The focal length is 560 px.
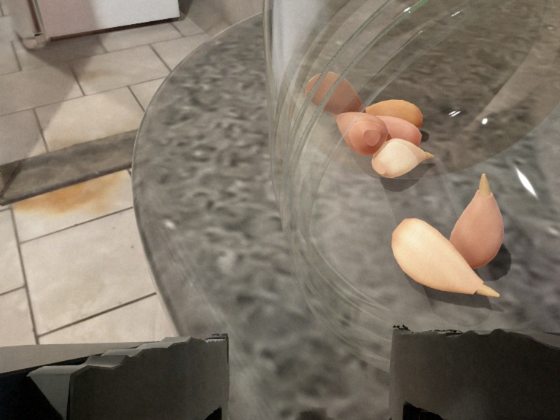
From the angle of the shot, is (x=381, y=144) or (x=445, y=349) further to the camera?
(x=381, y=144)

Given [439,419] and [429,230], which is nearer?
[439,419]

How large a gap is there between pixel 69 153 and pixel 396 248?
1.592 metres

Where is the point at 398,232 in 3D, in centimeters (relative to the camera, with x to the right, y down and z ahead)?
(3.2, 0.6, 15.0)

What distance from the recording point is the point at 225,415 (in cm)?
8.7

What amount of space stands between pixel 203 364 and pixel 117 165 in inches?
61.38

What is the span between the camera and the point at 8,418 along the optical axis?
0.027 meters

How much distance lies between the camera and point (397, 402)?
8.5 cm

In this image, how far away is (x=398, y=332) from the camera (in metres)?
0.085

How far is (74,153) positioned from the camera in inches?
62.93

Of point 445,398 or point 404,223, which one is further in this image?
point 404,223

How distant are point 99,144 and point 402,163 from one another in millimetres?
1568

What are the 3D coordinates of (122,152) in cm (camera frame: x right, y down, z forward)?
(-45.4, -16.7, 160.0)

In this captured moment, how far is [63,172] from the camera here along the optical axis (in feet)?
5.003

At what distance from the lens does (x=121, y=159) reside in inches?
61.83

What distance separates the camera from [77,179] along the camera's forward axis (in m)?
1.514
